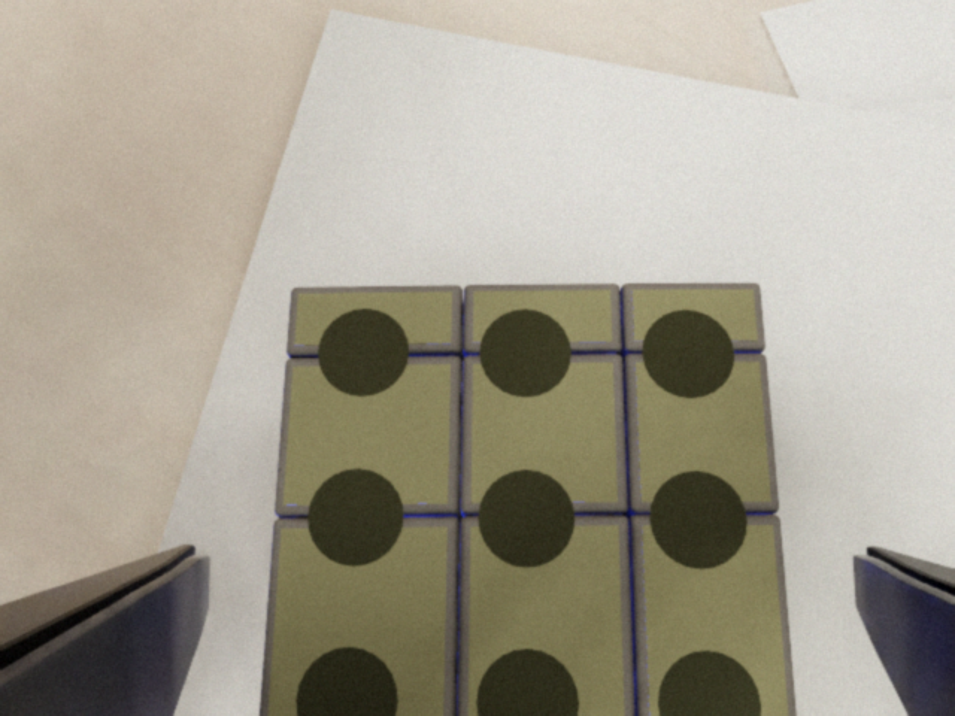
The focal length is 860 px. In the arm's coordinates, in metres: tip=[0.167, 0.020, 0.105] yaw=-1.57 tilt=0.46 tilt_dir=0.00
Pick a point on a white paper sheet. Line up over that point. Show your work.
White paper sheet: at (927, 112)
Going straight down, the gripper lands at: (518, 596)
Offset right in the image ≈ 0.086 m
Offset up in the image ≈ 0.096 m
Image right, in the arm's axes = (cos(yaw), sin(yaw)) = (cos(-1.57), sin(-1.57)) = (0.001, -1.000)
Image up, in the arm's axes = (-sin(yaw), cos(yaw)) = (1.000, 0.001)
Move = offset right × image right + offset up × image up = 0.086 × (0.001, -1.000) + 0.096 × (1.000, 0.001) = (0.096, -0.086) m
Target = tip + move = (0.167, 0.020) + (0.096, -0.086) = (0.263, -0.066) m
Length of the move = √(0.096² + (-0.086)²) = 0.129 m
Lined up before moving (within 0.02 m)? 0.129 ≥ 0.02, so no
